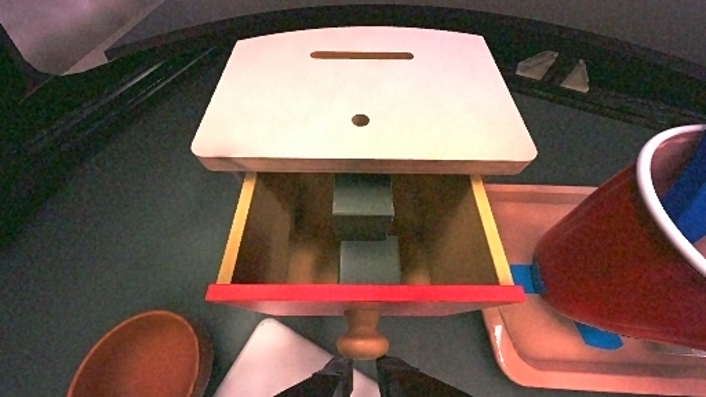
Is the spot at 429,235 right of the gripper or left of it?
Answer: Right.
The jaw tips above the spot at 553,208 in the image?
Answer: No.
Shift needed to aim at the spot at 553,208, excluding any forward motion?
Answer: Right: 0.173 m / up: 0.077 m.
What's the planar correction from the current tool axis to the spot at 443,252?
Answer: Right: 0.049 m / up: 0.052 m.
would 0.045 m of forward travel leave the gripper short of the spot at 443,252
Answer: No.
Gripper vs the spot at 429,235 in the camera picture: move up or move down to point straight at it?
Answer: Up.
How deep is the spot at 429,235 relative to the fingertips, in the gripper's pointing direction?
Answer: 0.046 m.
